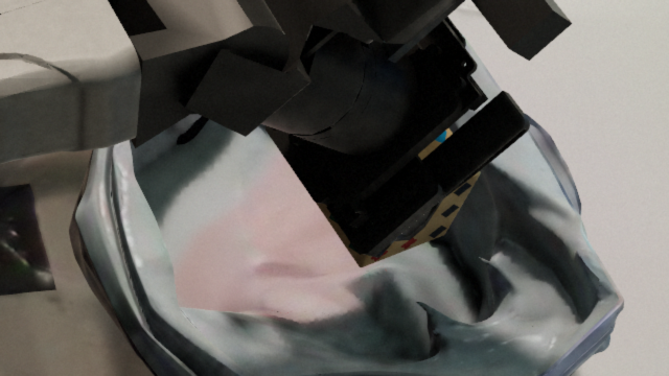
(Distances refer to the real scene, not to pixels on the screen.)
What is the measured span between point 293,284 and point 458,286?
108 mm

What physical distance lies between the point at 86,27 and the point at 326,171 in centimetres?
21.1

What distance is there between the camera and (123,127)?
0.660 metres

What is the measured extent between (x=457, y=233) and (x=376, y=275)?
0.260ft

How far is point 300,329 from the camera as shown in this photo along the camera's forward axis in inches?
38.24

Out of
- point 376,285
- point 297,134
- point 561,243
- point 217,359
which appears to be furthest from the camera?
point 376,285

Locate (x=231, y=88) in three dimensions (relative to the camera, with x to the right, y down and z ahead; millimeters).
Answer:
(-39, -38, 665)

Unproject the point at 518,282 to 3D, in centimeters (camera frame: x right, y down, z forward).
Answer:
(10.4, 5.3, 98.0)

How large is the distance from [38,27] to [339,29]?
0.128 m

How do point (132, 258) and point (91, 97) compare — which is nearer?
point (91, 97)

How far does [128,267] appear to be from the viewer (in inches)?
35.18

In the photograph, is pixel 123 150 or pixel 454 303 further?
pixel 454 303

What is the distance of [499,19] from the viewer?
754 mm

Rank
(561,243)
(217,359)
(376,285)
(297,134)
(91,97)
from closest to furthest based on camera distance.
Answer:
(91,97), (297,134), (217,359), (561,243), (376,285)

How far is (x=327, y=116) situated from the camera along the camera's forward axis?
0.744 m

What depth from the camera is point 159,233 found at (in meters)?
0.893

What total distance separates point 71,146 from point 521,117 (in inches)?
9.20

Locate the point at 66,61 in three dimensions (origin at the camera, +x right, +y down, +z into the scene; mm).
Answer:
(-96, -45, 625)

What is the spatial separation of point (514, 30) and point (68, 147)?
0.206 m

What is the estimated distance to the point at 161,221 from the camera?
1.038m

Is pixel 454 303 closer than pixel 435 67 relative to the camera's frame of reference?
No

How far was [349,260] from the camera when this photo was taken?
3.454 ft

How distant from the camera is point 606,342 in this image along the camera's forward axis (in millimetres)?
947
